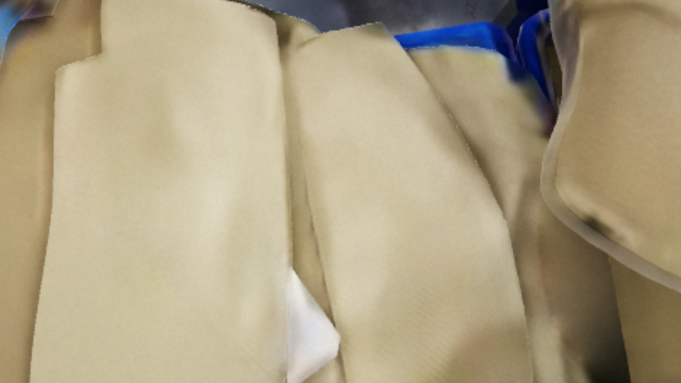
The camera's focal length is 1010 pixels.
The image puts the point at x=510, y=337 at a depth of 99.9 cm.
The vector from the point at x=415, y=118 to the point at x=594, y=248 has a length of 23.1 cm.
The point at x=594, y=248 is at a depth of 104.7 cm.
The camera is separated from the point at x=209, y=216 by 98.6 cm.
In this image, the depth of the point at x=520, y=199 is roughly 104.1 cm.
The z-distance from the camera to the point at x=415, y=118 is 101.7 cm.
The camera is separated from the point at x=478, y=45 by 110.0 cm.
